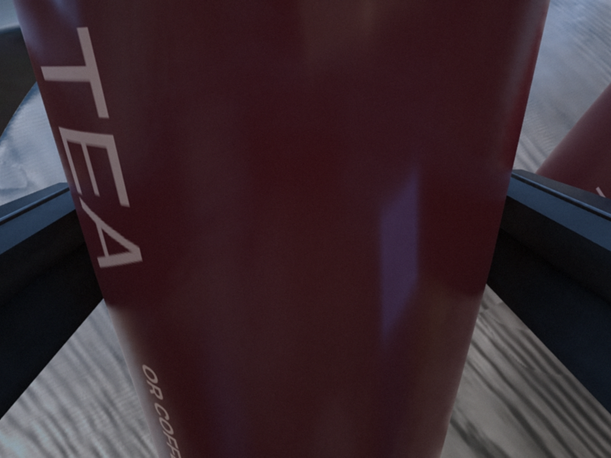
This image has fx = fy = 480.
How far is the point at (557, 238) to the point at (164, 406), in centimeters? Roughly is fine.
6cm.

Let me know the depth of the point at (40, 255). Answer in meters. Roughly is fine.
0.07m.

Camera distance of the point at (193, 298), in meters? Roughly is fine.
0.06m.

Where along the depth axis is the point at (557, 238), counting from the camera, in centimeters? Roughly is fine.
7cm.

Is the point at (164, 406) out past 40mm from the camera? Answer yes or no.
Yes.

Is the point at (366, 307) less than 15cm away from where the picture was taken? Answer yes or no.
Yes.

